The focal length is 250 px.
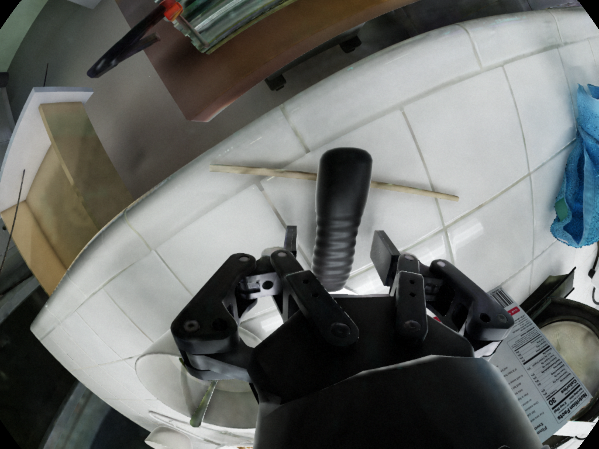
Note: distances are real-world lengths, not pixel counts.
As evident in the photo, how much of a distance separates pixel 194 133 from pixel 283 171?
105.3cm

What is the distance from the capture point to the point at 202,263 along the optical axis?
0.19 m

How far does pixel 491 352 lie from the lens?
7.6 centimetres

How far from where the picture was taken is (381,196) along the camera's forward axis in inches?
6.60

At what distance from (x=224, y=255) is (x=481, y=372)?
0.18 m

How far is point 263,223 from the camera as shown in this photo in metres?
0.18

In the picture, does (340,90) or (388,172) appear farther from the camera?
(388,172)

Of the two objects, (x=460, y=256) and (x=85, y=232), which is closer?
(x=460, y=256)

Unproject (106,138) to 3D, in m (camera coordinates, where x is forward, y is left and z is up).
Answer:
(0.998, 1.051, 0.467)

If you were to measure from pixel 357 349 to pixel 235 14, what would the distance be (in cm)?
30.5

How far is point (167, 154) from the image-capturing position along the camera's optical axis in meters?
1.05

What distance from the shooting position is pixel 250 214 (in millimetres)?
174

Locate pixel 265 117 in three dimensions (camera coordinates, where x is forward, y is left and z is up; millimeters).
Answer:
(148, 22, 69)

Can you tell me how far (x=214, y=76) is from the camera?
254 mm

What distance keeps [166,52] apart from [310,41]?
190mm

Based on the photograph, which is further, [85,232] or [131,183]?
[131,183]

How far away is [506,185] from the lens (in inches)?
6.32
